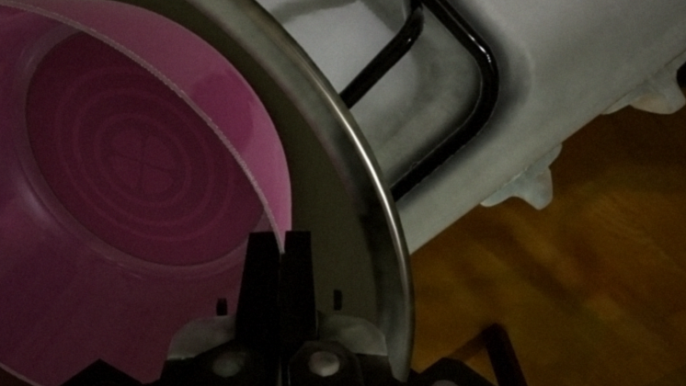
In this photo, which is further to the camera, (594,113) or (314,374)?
(594,113)

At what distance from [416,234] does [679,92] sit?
12.9 cm

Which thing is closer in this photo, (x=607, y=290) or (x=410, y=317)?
(x=410, y=317)

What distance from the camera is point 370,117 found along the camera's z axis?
0.844 ft

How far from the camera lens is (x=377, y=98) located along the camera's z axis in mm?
253

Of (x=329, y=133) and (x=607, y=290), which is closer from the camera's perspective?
(x=329, y=133)

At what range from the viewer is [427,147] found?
0.249m

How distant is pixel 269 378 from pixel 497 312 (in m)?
1.546

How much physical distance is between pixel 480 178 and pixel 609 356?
1650 millimetres

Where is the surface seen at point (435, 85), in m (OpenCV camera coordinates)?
(0.039, -0.046, 0.248)

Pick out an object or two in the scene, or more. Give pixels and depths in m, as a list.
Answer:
- stove grate (393, 55): 0.189 m

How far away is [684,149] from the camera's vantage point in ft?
4.334

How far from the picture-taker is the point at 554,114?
0.232 metres

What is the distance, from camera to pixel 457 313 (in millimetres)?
1561

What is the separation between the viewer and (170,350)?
0.325 ft

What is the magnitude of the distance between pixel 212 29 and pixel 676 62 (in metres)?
0.203

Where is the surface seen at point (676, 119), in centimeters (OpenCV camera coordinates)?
(70.0, -15.3, 128.1)

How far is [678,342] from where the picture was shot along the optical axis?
165.1 cm
